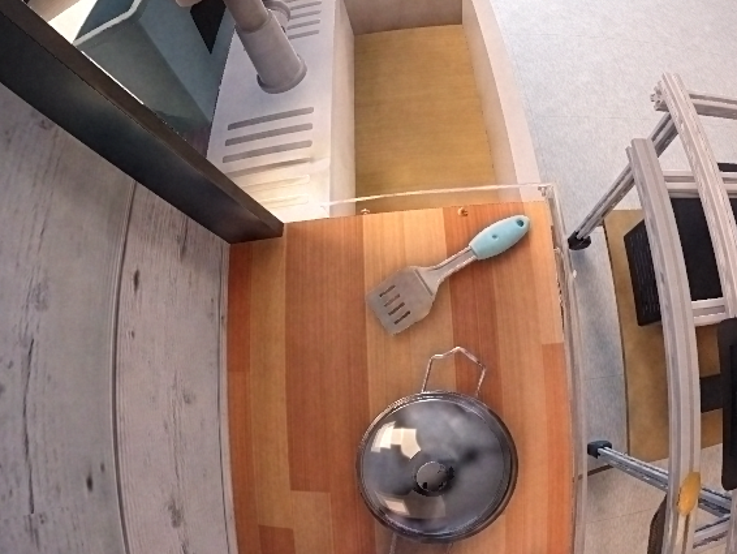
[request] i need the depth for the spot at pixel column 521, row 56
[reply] Estimated at 90.6 cm.
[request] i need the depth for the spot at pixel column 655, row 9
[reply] Estimated at 88.3 cm.
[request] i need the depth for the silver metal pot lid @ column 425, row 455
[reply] Estimated at 20.3 cm.
